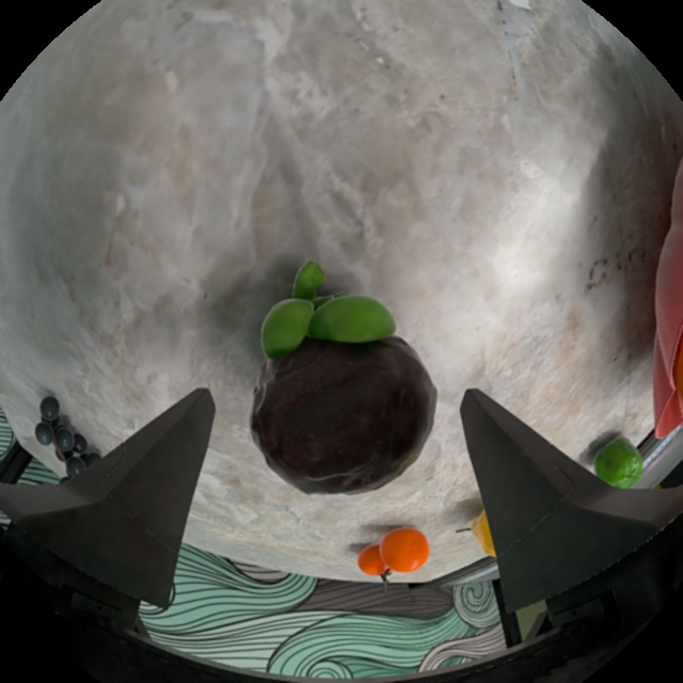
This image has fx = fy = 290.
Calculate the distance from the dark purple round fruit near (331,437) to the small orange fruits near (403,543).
Around 19.5 cm, point to point.
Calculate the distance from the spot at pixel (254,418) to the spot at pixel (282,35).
Around 12.8 cm, point to point.
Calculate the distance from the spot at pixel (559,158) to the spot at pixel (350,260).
Around 9.9 cm, point to point.
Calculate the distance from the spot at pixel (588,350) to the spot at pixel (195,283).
Around 20.3 cm, point to point.
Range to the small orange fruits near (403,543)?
It's 18.9 cm away.
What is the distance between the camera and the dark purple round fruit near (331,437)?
Looks like 6.6 cm.
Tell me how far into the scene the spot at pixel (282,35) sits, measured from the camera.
5.6 cm.
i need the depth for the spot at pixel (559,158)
I'd say 7.5 cm.
